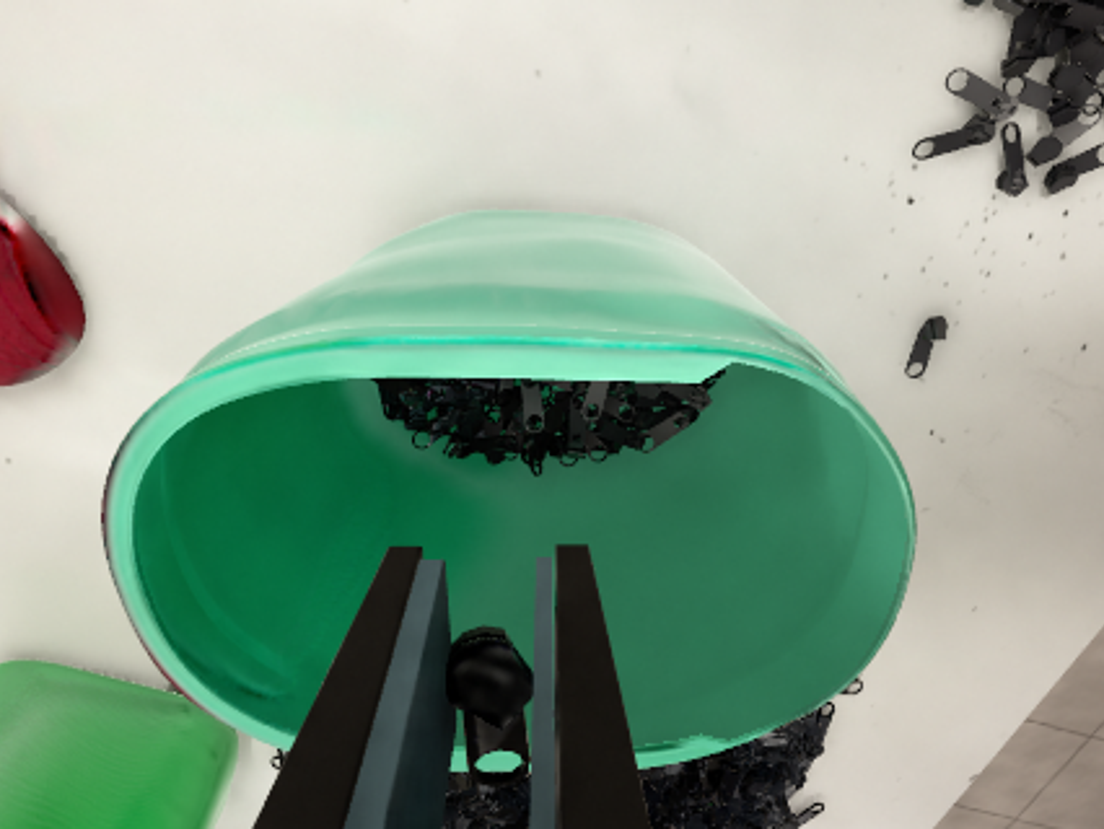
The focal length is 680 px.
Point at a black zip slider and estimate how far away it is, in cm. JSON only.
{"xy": [1030, 91], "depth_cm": 27.8}
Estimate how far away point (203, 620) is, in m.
0.172
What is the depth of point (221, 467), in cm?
19.6
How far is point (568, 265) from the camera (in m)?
0.185
